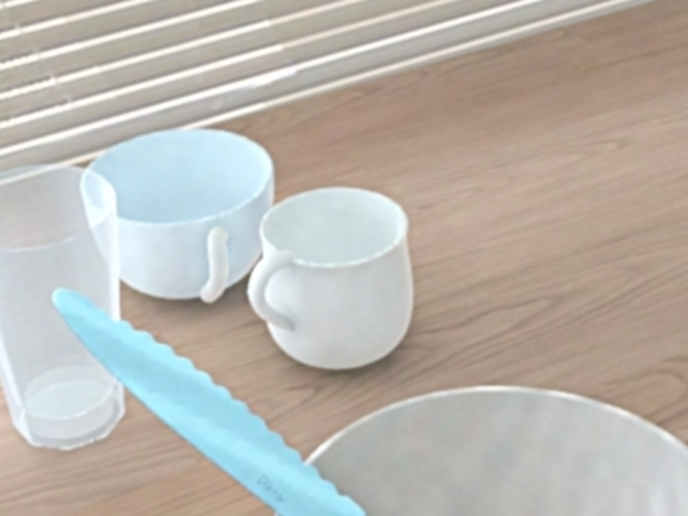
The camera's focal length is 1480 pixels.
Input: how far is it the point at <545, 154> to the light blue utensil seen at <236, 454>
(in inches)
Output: roughly 18.8 inches
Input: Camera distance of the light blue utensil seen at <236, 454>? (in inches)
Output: roughly 24.6 inches
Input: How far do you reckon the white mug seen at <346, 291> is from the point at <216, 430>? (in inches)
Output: roughly 7.4 inches
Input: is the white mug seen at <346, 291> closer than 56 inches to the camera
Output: yep
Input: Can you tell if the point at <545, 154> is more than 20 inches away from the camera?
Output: yep
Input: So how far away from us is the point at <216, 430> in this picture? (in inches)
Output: roughly 24.8 inches
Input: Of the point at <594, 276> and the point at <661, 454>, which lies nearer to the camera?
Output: the point at <661, 454>
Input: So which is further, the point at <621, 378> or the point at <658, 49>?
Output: the point at <658, 49>
